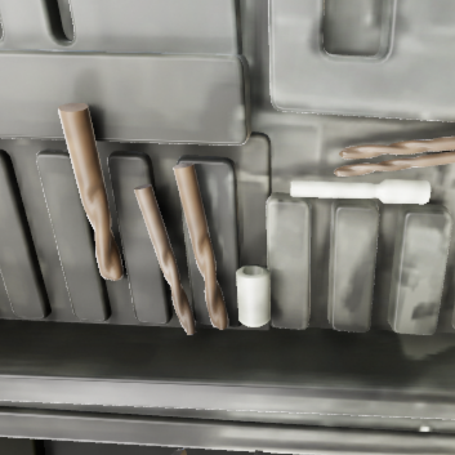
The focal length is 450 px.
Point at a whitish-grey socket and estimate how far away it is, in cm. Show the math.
Position in the image: (251, 295)
Endpoints: (252, 264), (256, 327)
Size in pixels = sqrt((256 - 252)^2 + (327 - 264)^2) = 63 px
True size: about 1.9 cm
Distance = focal length * true size / size in pixels = 450 * 1.9 / 63 = 13.6 cm
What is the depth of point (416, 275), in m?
0.133
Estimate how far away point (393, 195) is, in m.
0.122
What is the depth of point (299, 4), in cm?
10.0
